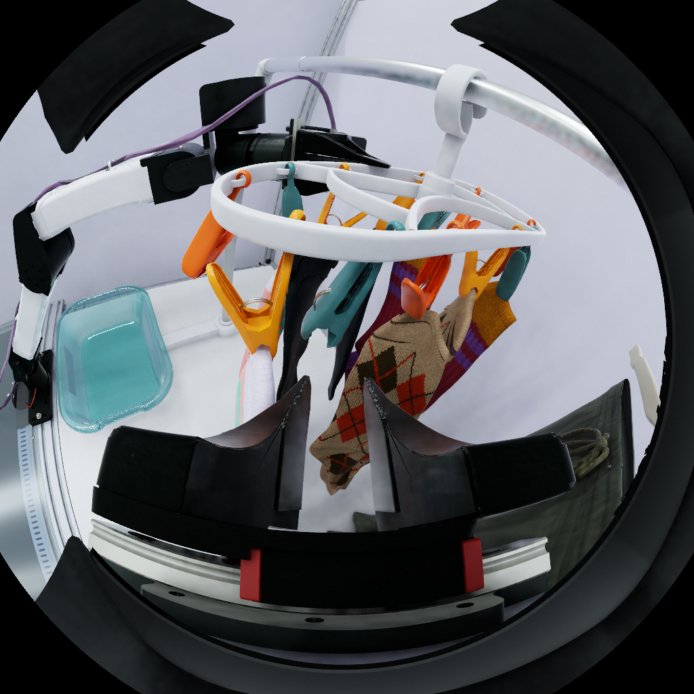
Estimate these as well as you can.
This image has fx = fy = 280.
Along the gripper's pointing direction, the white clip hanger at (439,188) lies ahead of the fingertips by 10.8cm.
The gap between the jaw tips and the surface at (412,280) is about 19.9cm.
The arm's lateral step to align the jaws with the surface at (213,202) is 5.2cm left.
